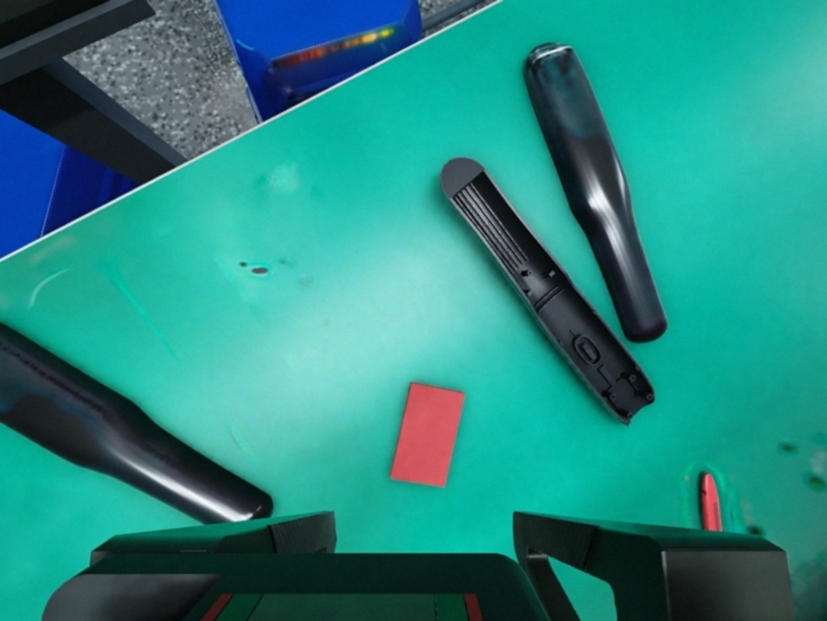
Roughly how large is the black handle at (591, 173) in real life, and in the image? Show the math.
Physical span ≈ 22.7 cm
Edges: (543, 43), (653, 341)
Apparent span = √((653 - 543)² + (341 - 43)²) = 318 px
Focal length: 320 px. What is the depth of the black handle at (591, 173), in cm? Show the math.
Depth = focal length · physical span / apparent span = 320 · 22.7 / 318 = 22.8 cm
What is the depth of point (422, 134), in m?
0.227
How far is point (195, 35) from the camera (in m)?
1.046
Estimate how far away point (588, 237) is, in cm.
24.1
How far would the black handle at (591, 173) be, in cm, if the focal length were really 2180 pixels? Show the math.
Depth = focal length · physical span / apparent span = 2180 · 22.7 / 318 = 155.6 cm
